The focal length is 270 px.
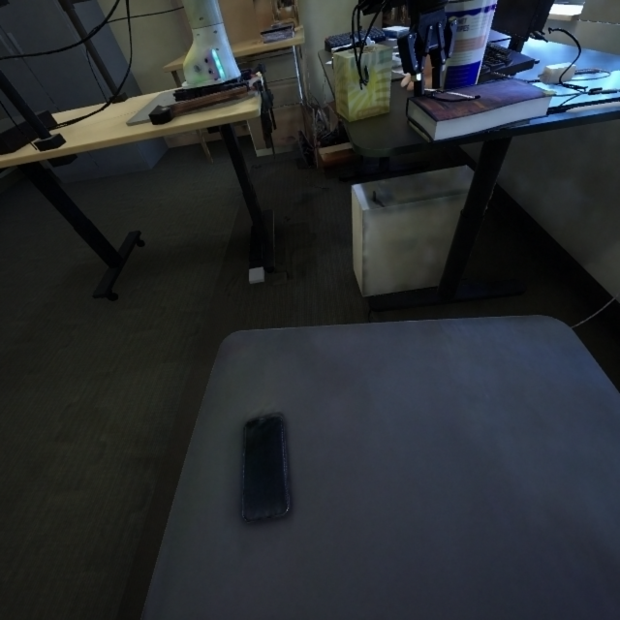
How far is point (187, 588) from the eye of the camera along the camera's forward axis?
0.41m

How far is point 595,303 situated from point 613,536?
100.2cm

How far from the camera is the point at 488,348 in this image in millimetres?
573

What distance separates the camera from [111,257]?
1537 mm

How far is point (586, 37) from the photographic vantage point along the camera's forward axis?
97.6cm

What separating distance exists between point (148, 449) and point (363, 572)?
2.905 feet

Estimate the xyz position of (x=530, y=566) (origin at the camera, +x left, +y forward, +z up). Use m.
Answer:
(-0.294, 0.367, -0.342)

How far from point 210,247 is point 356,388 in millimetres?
1498

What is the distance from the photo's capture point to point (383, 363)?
0.58 meters

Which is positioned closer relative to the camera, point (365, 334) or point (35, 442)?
point (365, 334)

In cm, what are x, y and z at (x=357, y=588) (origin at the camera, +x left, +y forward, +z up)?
(-6.6, 37.8, -38.3)

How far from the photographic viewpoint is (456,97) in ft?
1.93

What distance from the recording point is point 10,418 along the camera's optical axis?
1.14 metres

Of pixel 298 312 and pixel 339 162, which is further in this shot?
pixel 339 162

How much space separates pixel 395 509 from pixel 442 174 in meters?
1.08

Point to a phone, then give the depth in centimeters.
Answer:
[267,489], 46.2 centimeters

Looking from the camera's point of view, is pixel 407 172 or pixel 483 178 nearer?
pixel 483 178

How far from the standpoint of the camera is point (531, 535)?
15.15 inches
